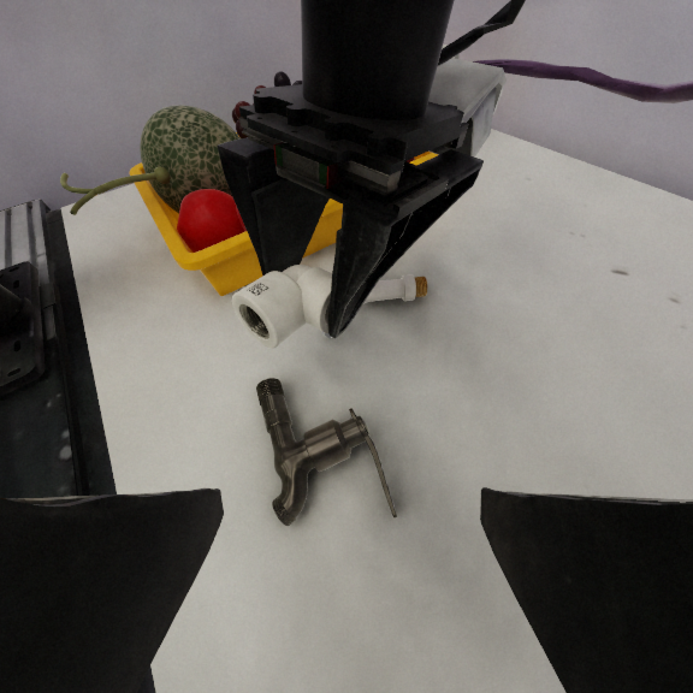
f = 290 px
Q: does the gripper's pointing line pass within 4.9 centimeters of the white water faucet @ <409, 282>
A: No
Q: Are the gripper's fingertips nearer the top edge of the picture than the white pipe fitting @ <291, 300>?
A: No
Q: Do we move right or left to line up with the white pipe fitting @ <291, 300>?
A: Left
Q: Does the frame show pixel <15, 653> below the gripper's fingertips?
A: Yes
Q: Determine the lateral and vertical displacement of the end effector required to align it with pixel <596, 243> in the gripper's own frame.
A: 28.5 centimeters right / 8.3 centimeters up
